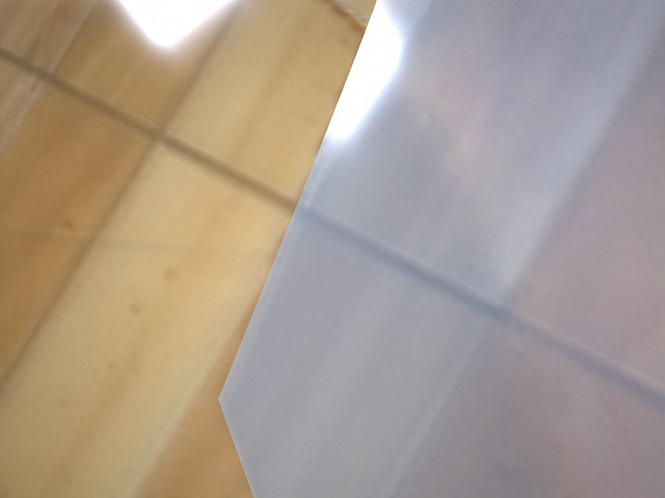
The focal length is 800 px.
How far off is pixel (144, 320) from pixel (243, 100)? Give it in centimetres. Approx. 7.7 cm
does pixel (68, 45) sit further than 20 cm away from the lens Yes
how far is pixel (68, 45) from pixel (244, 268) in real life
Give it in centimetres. Approx. 12.7 cm
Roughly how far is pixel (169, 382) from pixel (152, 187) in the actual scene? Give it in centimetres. Approx. 6.6 cm
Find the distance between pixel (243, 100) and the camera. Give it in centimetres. Approx. 25.7 cm
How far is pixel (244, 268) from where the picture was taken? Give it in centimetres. Approx. 23.7 cm
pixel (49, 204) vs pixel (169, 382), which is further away Pixel (49, 204)
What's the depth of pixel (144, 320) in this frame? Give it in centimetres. Approx. 24.6 cm
